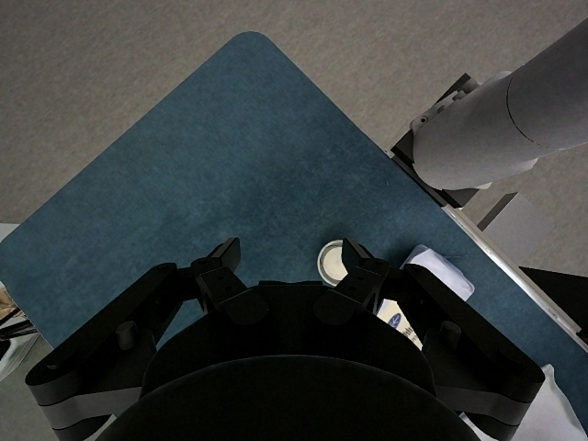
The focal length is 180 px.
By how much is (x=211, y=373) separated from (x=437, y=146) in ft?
1.27

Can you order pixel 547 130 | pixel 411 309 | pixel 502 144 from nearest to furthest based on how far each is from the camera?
pixel 411 309 → pixel 547 130 → pixel 502 144

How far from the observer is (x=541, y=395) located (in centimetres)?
29.5

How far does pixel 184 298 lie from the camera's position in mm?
96

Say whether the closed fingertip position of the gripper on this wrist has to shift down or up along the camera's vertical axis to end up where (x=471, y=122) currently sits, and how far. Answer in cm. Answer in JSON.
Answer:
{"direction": "up", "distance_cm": 15.4}

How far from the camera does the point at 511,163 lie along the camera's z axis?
237 millimetres

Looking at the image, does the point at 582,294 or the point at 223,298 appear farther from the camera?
the point at 582,294

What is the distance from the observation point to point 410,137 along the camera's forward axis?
1.096 ft

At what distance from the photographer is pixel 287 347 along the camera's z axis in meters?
0.05

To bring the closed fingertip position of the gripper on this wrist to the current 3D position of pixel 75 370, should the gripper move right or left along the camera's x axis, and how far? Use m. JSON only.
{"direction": "left", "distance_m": 0.055}

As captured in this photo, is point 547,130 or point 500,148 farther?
point 500,148

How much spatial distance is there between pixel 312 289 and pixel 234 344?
0.04 m

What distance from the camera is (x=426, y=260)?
0.886ft

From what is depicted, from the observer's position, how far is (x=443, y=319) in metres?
0.07

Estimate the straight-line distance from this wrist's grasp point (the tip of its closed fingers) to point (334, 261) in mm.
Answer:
160

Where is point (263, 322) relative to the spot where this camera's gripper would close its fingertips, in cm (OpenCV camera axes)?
(-0.7, 0.9, -9.9)

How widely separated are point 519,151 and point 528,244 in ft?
0.95

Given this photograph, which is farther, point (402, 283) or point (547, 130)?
point (547, 130)

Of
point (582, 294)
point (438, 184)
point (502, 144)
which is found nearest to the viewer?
point (502, 144)

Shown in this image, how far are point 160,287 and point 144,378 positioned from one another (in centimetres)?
4.2

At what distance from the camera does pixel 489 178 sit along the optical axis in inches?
11.19

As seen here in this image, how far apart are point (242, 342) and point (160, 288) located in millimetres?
55

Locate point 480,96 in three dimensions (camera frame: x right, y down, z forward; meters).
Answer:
(0.253, -0.169, 0.238)

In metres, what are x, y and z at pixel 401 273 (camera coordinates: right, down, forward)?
(0.061, 0.030, 0.100)

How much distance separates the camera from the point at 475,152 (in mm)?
245

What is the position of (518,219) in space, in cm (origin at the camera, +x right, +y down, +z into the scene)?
(46.5, -0.3, 36.3)
